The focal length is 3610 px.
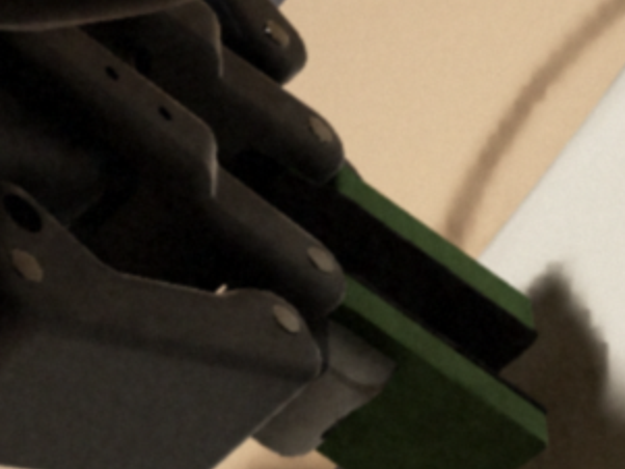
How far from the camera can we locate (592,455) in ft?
1.776

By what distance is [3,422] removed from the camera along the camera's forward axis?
435mm

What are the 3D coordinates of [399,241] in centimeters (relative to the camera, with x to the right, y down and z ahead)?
(1.2, 0.1, 50.5)

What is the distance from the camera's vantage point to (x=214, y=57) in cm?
48.8

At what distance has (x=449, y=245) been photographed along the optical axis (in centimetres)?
51.4

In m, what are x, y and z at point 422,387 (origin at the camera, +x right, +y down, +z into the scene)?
(0.015, 0.021, 0.490)

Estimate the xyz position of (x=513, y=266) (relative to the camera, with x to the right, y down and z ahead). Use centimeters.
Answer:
(3.3, 0.5, 59.4)

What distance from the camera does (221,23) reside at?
512 mm

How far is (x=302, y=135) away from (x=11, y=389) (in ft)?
0.274

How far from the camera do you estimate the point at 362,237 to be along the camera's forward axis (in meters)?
0.504

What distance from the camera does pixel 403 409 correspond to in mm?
493

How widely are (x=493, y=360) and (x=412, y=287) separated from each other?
18mm

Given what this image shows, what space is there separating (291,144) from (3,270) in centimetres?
8.4

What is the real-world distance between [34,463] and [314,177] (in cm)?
7.4

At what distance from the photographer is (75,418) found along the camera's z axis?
441 mm

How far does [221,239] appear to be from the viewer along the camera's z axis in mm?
469
